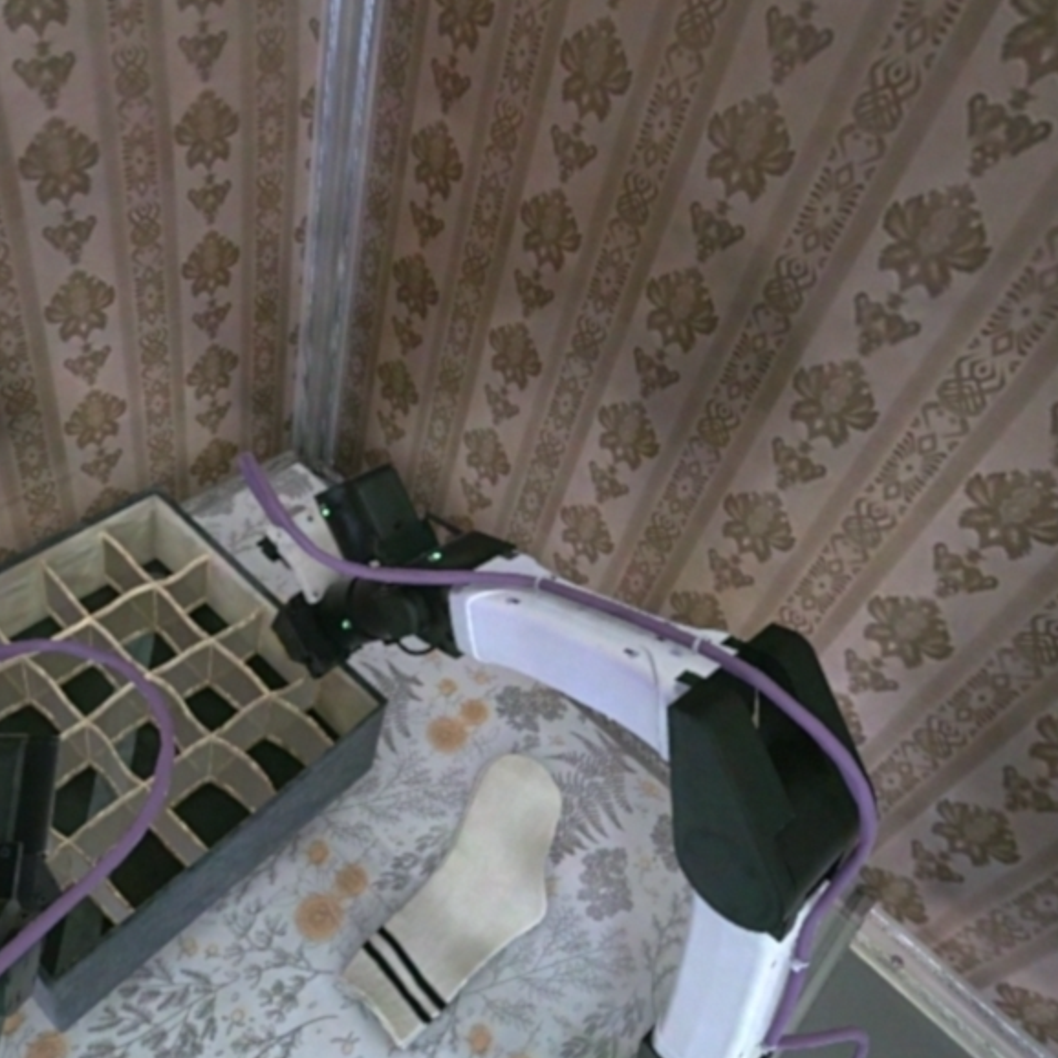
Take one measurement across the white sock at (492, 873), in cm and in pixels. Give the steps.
True size: about 27.1 cm
Edge pixels: (384, 1025), (556, 785)
Apparent size = sqrt((556 - 384)^2 + (1025 - 785)^2) = 295 px
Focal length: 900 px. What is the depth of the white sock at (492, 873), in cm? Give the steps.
Depth = focal length * true size / apparent size = 900 * 27.1 / 295 = 82.7 cm
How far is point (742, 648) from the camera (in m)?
0.463
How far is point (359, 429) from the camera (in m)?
1.127
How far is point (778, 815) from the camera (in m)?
0.426
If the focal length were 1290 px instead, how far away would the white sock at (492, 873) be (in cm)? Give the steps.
Depth = focal length * true size / apparent size = 1290 * 27.1 / 295 = 118.5 cm
